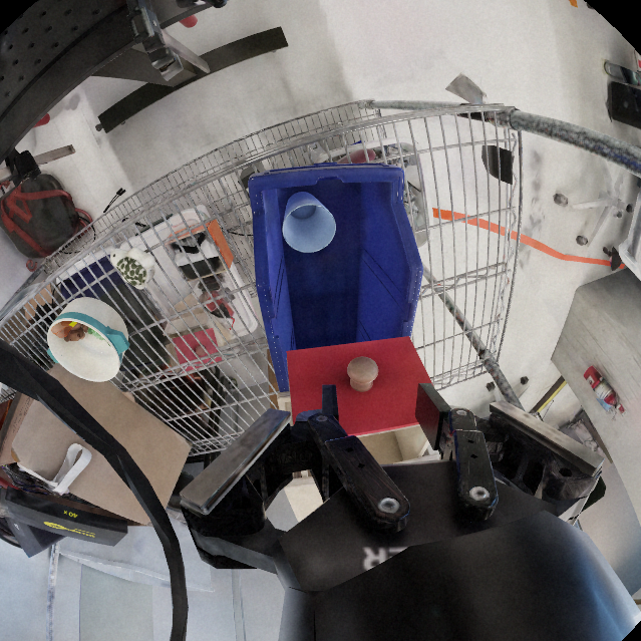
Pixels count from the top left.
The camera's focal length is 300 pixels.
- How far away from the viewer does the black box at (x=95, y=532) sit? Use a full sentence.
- In this image, the depth of the black box at (x=95, y=532) is roughly 14.7 inches.
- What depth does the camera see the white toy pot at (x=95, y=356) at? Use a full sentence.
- The white toy pot at (x=95, y=356) is at a depth of 15.5 inches.
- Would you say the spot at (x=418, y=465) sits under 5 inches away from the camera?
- Yes.
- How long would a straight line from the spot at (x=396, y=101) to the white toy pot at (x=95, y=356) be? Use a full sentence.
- The direct distance between the spot at (x=396, y=101) and the white toy pot at (x=95, y=356) works out to 31.4 inches.
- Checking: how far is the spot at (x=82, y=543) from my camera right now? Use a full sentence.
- In camera coordinates, the spot at (x=82, y=543) has a depth of 20.6 inches.
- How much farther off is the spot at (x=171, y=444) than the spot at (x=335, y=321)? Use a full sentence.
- Measured from the camera, the spot at (x=171, y=444) sits behind the spot at (x=335, y=321) by 4.6 inches.
